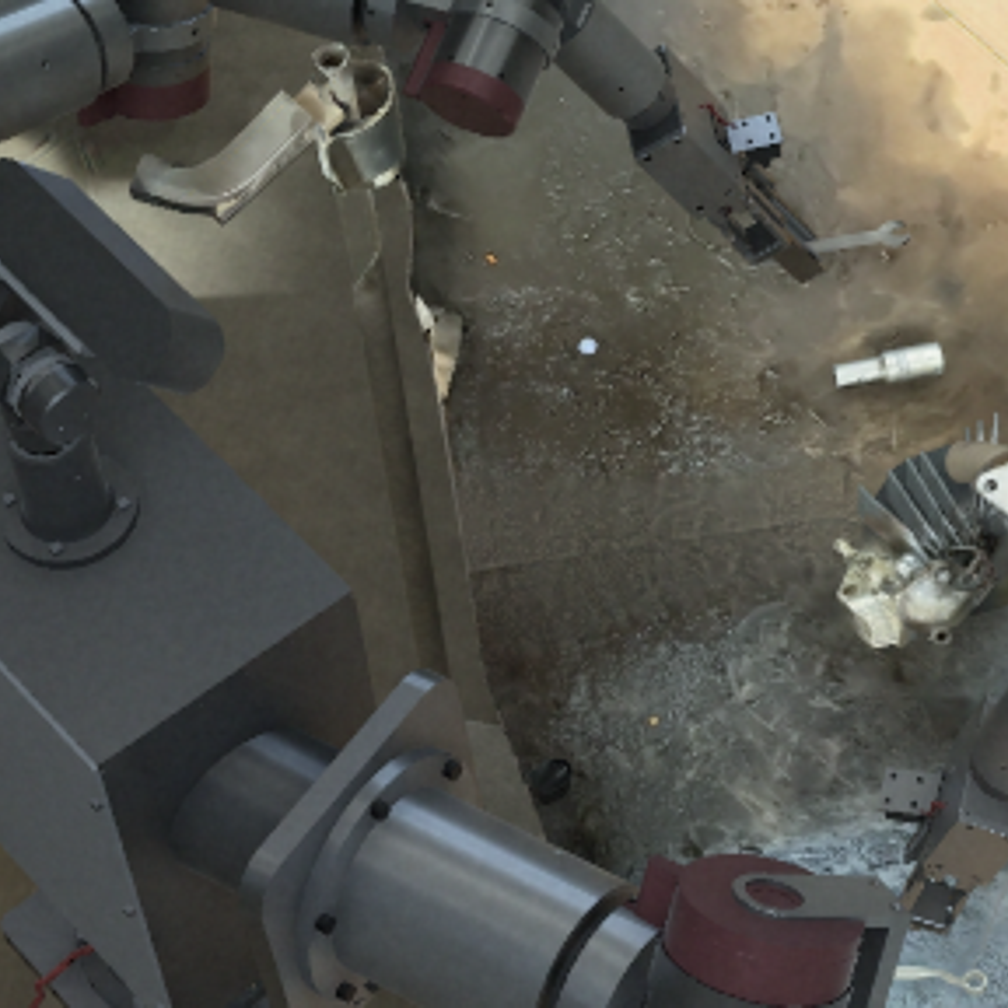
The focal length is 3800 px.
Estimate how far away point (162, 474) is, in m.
1.968
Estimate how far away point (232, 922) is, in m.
2.043
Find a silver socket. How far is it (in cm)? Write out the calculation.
Position in the image: (925, 362)
Endpoints: (833, 378), (940, 357)
Size in pixels = sqrt((940 - 833)^2 + (378 - 357)^2) = 109 px
Actual size: about 7.6 cm
Distance from the camera = focal length * actual size / size in pixels = 3800 * 7.6 / 109 = 265.0 cm
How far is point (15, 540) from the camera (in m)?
1.934
